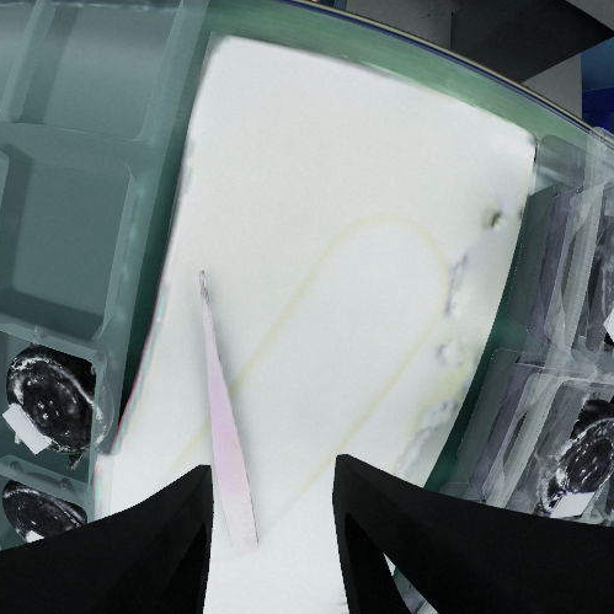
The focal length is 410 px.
| left or right from the gripper to the surface at 335,186 | right |
| the surface at 188,110 forward offset from fingertips along the approach axis | 56 millimetres |
| L/R offset from the fingertips to the surface at 455,103 | 69 millimetres to the right |
